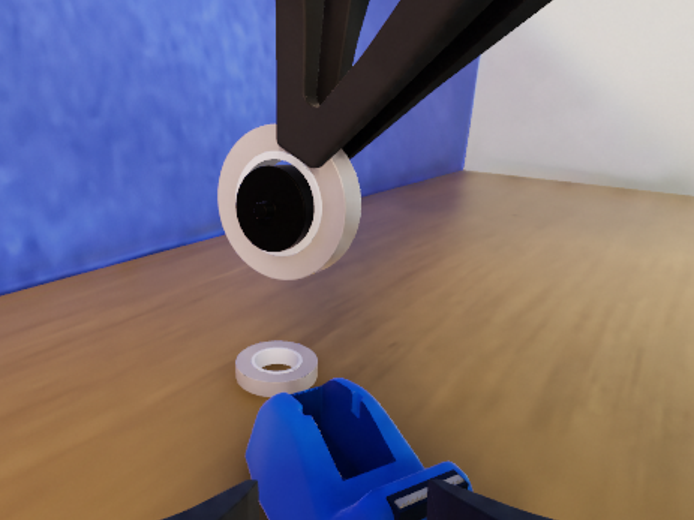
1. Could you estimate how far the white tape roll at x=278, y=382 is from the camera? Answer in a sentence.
The camera's distance to the white tape roll at x=278, y=382 comes out to 266 millimeters.
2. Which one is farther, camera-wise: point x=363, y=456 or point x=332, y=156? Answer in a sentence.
Depth comparison of point x=363, y=456 and point x=332, y=156: the farther is point x=363, y=456.
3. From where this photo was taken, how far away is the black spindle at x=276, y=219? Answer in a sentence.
The image puts the black spindle at x=276, y=219 at a depth of 139 millimeters.
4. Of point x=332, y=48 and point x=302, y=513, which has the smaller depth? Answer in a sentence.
Of point x=332, y=48 and point x=302, y=513, the shallower in depth is point x=332, y=48.
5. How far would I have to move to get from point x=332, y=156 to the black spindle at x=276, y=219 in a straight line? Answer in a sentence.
The segment joining point x=332, y=156 and the black spindle at x=276, y=219 has a length of 24 millimeters.
